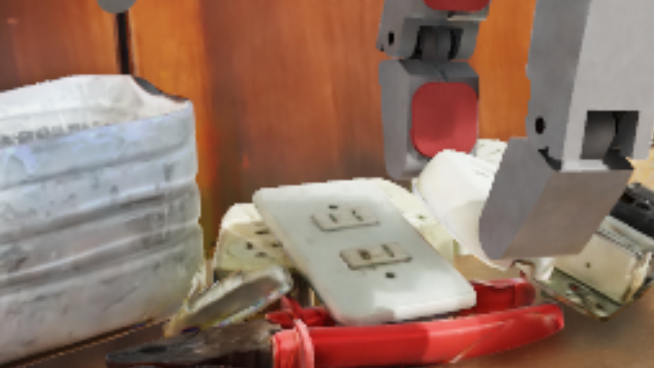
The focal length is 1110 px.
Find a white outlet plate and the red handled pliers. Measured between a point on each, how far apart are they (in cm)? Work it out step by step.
White outlet plate: pixel (361, 256), depth ≈ 52.9 cm
Red handled pliers: pixel (505, 304), depth ≈ 53.0 cm
Offset across the image ≈ 7.3 cm
Depth offset = 53.0 - 52.9 = 0.1 cm
Distance = √(offset across the image² + depth offset²) = √(7.3² + 0.1²) = 7.3 cm
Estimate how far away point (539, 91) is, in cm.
36.8
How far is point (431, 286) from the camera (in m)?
0.514
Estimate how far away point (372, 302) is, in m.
0.498
